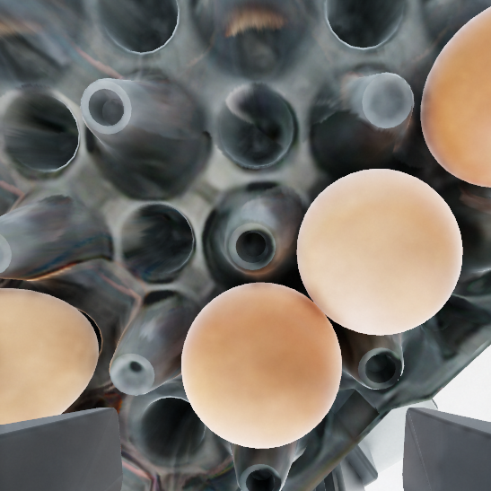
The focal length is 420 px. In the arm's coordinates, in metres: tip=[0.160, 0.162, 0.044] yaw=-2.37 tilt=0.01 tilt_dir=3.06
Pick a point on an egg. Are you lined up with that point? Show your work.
Egg: pixel (369, 253)
Where the gripper would land: (265, 412)
Offset right in the image ≈ 0.020 m
Offset up in the image ≈ 0.031 m
Image right, in the arm's axes = (cos(yaw), sin(yaw)) = (cos(-2.37), sin(-2.37)) = (-0.717, -0.697)
Image up, in the arm's axes = (-sin(yaw), cos(yaw)) = (0.697, -0.717)
Move = offset right * image right + offset up * image up = 0.020 * (-0.717, -0.697) + 0.031 * (0.697, -0.717) = (0.007, -0.036) m
New position = tip + move = (0.160, 0.162) + (0.007, -0.036) = (0.167, 0.126) m
Length of the move = sqrt(0.007^2 + (-0.036)^2) = 0.037 m
Lined up (within 0.02 m)? 0.037 >= 0.02, so no
